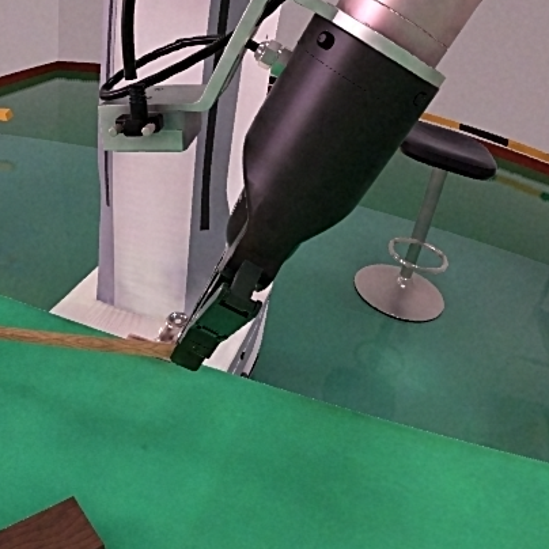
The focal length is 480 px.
So how far away from us is pixel <485, 174> in this picture (m)? Digits only.
1.42
Measure the straight-line distance from pixel <371, 458> to pixel <129, 303>. In m, please. Digits only.
0.77
Say the depth of pixel <129, 303>. In m, please. Digits only.
1.04
